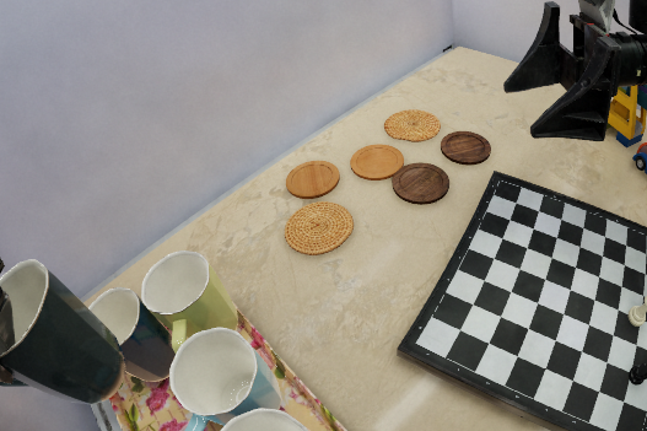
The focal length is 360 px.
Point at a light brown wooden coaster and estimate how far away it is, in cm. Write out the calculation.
Location: (386, 166)
Opposite edges: (349, 162), (403, 162)
Apparent span = 403 - 349 = 54 px
True span ≈ 9.1 cm
Distance = focal length × true span / apparent span = 360 × 9.1 / 54 = 60.7 cm
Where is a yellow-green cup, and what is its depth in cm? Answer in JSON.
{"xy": [174, 281], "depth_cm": 40.3}
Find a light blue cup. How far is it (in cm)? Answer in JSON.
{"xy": [231, 367], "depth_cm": 35.3}
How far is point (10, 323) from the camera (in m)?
0.160
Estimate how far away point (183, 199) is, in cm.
61.3
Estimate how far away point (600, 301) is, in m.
0.305
